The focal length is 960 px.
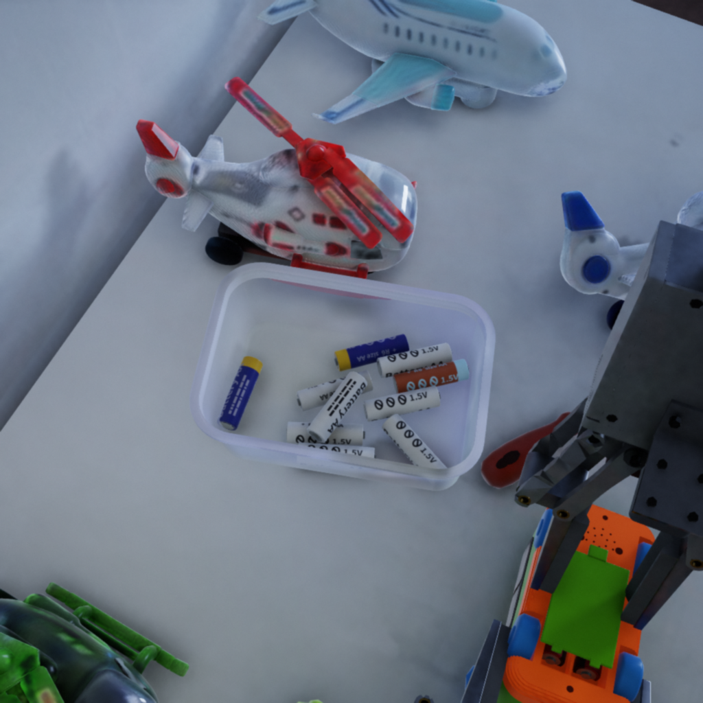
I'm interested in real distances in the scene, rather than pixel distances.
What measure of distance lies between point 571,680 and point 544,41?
17.74 inches

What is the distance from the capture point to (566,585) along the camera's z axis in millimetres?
491

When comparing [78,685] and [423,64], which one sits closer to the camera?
[78,685]

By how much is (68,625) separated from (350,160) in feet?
1.026

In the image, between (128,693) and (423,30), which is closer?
(128,693)

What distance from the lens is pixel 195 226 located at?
62.8 cm

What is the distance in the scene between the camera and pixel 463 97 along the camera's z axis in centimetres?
74.0

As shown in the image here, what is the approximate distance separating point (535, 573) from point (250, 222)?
0.297 meters

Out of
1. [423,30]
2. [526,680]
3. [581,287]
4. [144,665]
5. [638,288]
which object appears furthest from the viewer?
[423,30]

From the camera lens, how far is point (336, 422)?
0.600 metres

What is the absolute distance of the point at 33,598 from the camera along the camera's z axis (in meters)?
0.514

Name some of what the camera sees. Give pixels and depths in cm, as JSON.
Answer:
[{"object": "white battery", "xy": [430, 359], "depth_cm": 63.2}, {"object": "green battery cover", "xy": [574, 629], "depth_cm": 47.3}, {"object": "light blue toy airplane", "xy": [504, 43], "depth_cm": 69.0}]

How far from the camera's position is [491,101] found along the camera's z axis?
2.450ft

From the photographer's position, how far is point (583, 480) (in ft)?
1.463

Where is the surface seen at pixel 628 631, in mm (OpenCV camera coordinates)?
(143, 144, 492)

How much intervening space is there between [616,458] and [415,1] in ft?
1.410

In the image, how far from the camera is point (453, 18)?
695 mm

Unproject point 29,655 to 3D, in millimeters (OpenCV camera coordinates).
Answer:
(-153, 144, 454)
